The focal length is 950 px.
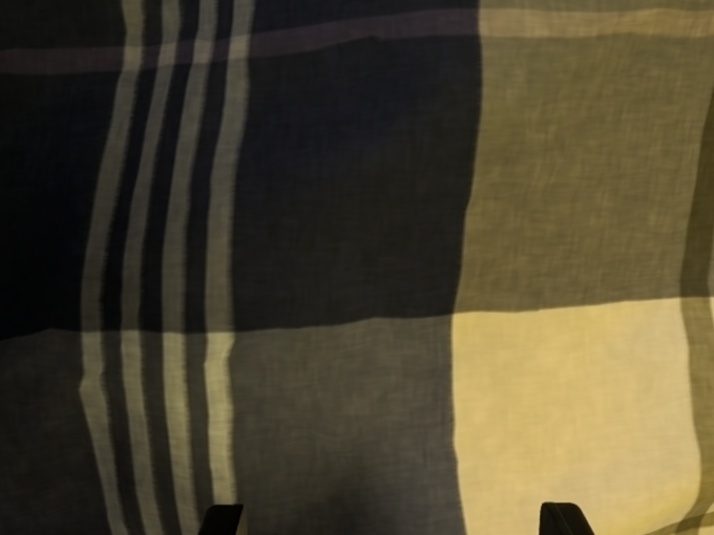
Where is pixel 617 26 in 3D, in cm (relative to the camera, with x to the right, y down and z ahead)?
(6.6, -6.1, 24.5)

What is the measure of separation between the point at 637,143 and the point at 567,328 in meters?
0.054

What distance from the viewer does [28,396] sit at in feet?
0.806

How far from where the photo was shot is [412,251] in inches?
9.78

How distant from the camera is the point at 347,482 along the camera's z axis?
255 millimetres

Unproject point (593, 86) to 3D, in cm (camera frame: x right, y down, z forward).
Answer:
(6.1, -4.7, 24.9)

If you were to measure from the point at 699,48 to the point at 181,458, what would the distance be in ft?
0.579

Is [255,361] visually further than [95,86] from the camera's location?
No

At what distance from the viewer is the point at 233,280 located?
23.9cm

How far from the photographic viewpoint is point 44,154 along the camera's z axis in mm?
260

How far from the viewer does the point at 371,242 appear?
0.801 feet

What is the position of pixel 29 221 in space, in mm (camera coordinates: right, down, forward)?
(-89, -12, 258)

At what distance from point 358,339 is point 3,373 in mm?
94

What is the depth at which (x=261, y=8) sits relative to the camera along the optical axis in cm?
25.6

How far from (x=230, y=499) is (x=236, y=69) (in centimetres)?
11.4

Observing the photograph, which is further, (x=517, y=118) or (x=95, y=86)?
(x=95, y=86)

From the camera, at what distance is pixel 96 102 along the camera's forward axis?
26.0cm

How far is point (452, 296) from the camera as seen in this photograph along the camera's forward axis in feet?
0.840

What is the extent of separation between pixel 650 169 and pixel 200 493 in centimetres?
15.2
